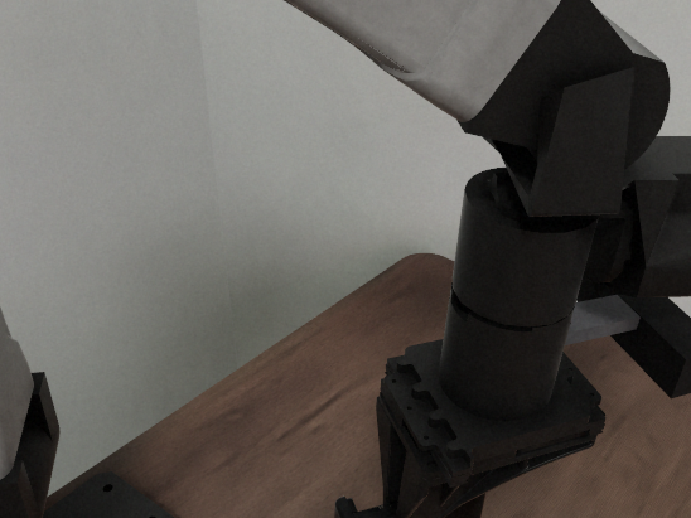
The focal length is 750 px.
Give me the range from the camera to the spot at pixel [531, 59]. A rough figure will do.
Its depth is about 9 inches.
Estimate depth: the spot at pixel [399, 100]. A rough figure will do.
It's roughly 27 inches from the lens.
Camera distance of the spot at pixel [564, 509]? A rough figure will do.
That's 19 inches.
i need the depth for the spot at pixel [420, 406]
A rough figure will do.
The depth is 14 inches.
Estimate how far from the lens the spot at pixel [518, 512] is. A rough figure will do.
It's 19 inches away.
